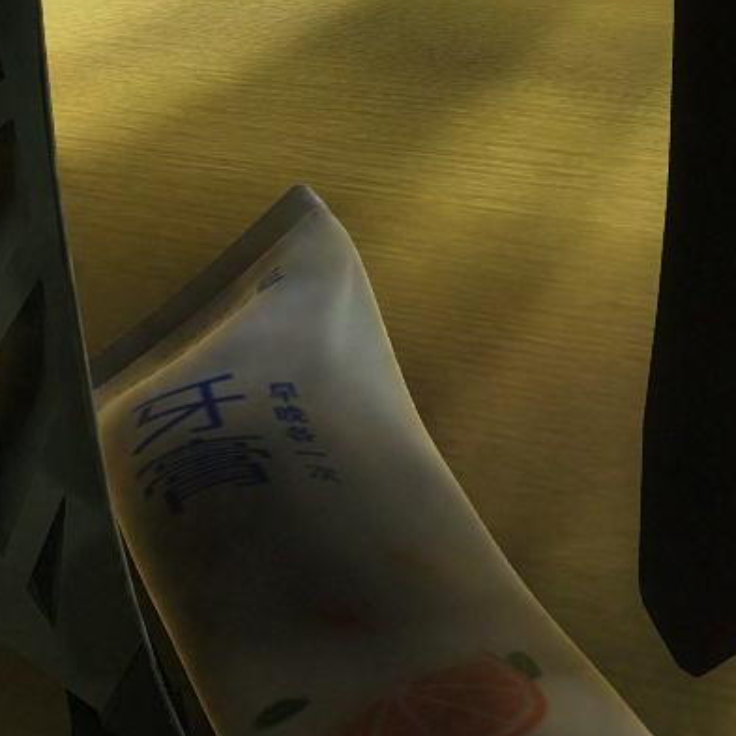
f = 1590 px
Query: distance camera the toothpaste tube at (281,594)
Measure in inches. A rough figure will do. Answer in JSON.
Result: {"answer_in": 6}
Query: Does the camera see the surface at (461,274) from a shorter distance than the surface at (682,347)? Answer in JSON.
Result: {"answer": false}
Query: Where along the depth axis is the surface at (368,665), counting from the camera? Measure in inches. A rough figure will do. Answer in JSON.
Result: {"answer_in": 6}
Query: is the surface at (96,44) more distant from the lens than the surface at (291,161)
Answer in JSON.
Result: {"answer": true}
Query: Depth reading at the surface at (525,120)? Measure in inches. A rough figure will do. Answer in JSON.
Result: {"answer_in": 14}
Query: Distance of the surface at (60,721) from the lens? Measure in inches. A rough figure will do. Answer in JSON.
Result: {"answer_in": 7}
